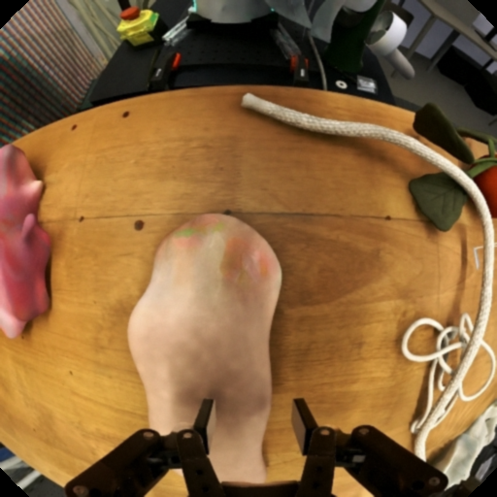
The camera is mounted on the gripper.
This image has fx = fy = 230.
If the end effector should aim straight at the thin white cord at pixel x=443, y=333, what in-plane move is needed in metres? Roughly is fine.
Right 0.19 metres; up 0.03 metres.

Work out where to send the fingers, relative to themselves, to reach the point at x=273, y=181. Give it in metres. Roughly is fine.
Right 0.02 metres; up 0.17 metres; forward 0.04 metres.

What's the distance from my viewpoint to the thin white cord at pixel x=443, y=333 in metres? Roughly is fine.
0.16 metres.

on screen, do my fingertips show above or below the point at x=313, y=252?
Below.

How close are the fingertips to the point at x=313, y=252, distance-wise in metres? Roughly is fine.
0.12 metres.

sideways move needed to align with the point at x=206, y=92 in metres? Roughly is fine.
Left 0.05 metres.

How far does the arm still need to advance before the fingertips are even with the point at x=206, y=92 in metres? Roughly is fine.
0.04 metres.

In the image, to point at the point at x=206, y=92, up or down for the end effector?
Up.

